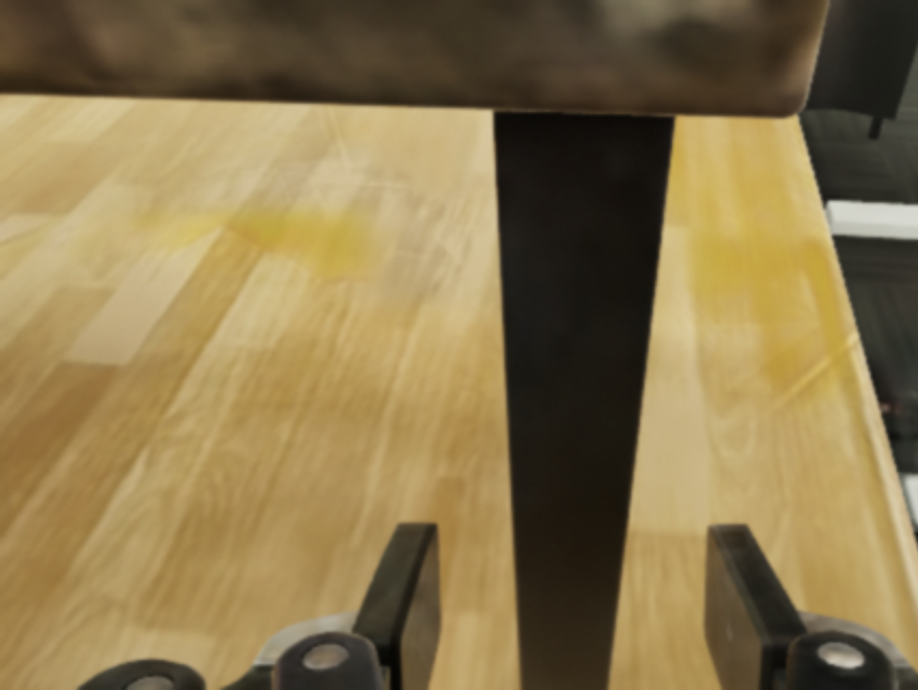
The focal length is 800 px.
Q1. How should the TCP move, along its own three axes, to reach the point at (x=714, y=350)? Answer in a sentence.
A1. The displacement from the fingertips to the point at (x=714, y=350) in the end-effector frame is 6.2 centimeters right, 0.1 centimeters up and 18.3 centimeters forward.

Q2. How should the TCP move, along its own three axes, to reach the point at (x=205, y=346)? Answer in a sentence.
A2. The displacement from the fingertips to the point at (x=205, y=346) in the end-effector frame is 14.3 centimeters left, 0.2 centimeters up and 18.4 centimeters forward.

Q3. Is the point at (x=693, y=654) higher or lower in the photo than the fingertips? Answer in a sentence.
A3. The point at (x=693, y=654) is lower in the photo.

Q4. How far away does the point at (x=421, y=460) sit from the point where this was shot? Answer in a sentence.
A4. The camera is separated from the point at (x=421, y=460) by 27.9 centimeters.

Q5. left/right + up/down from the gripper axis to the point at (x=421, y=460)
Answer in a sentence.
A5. To line the gripper up with the point at (x=421, y=460) in its own frame, it should move 4.9 centimeters left and 2.8 centimeters down.

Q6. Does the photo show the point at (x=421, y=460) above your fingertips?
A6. Yes.

